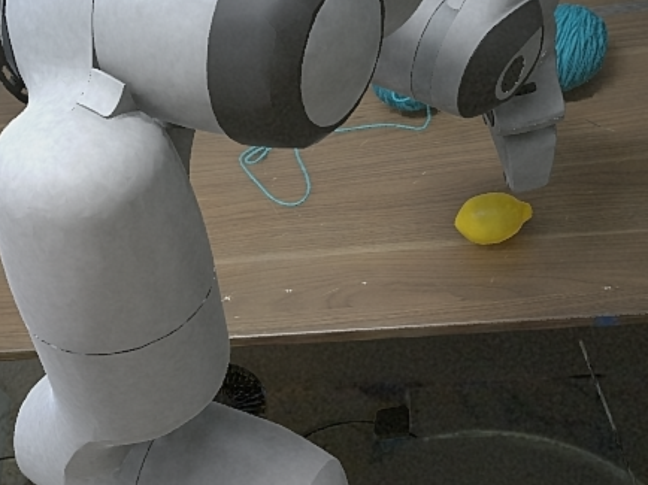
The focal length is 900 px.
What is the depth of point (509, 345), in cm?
195.0
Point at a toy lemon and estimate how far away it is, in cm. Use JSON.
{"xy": [475, 220], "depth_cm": 103.6}
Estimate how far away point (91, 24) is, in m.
0.409
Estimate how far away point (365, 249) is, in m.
1.110
